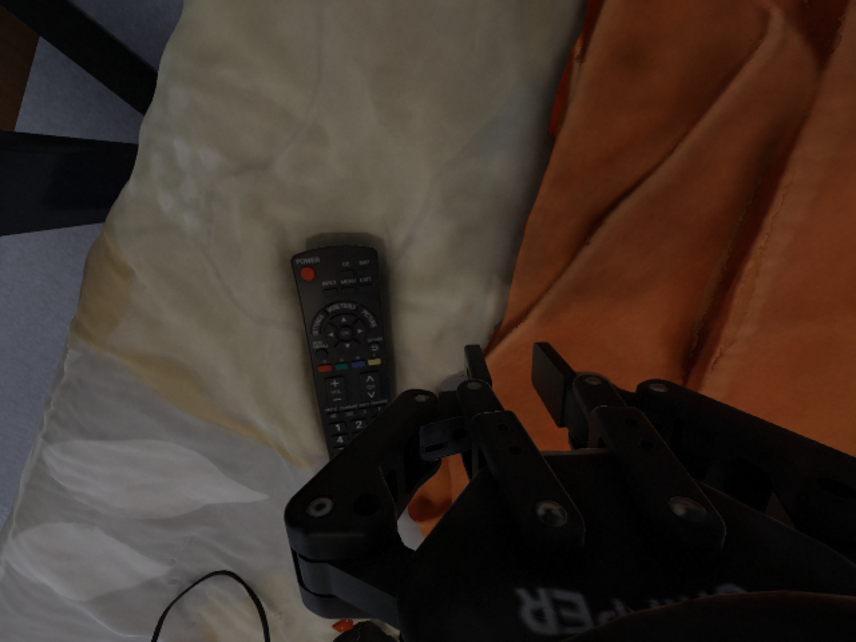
Tell me how much farther the gripper must advance to line up with the black remote. Measure in cm. Leave out the unit.
5.9

What move in the plane at right angles to the fingers makes the tool tip face the black remote head-on? Measure in cm. Leave out the unit. Count right and up as positive.
-8.5, -3.1

What translation, sideways and vertical only, points the jaws at pixel x=709, y=210? Measure in cm. Leave out the unit. Positive means right and up.
9.7, 6.7

What does the arm have to do, in the gripper's frame, to bring its fingertips to pixel x=190, y=541? Measure in cm. Leave out the unit. Use signs: + is right and up and forward.
-25.9, -23.2, 10.0

Side offset from my fingertips to pixel x=114, y=222? Measure in cm. Leave out the unit. Positive means right.
-23.9

Is pixel x=114, y=222 higher or lower than the gripper's aim point in the wrist camera, and by what distance? Measure in cm. Leave out the unit. Count up as positive.
5.8

